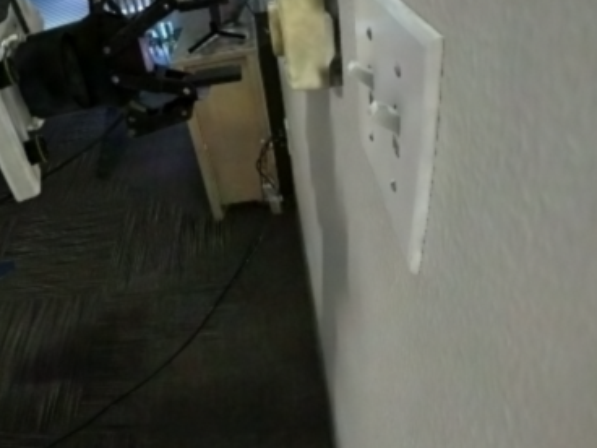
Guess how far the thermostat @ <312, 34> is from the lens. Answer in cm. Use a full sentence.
Relative to the camera, the thermostat @ <312, 34> sits at a depth of 32.1 cm.
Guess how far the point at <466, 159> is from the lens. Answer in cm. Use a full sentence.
Relative to the camera, the point at <466, 159> sits at a depth of 14.4 cm.
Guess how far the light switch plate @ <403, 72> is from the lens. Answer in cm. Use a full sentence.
Relative to the camera, the light switch plate @ <403, 72> sits at a depth of 18.0 cm.
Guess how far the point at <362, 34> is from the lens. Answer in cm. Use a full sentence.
Relative to the camera, the point at <362, 34> sits at a depth of 23.7 cm.
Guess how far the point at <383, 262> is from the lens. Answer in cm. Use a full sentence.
Relative to the camera, the point at <383, 262> sits at a depth of 29.9 cm.
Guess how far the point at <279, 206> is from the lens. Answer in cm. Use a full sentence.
Relative to the camera, the point at <279, 206> sits at a depth of 200.4 cm.
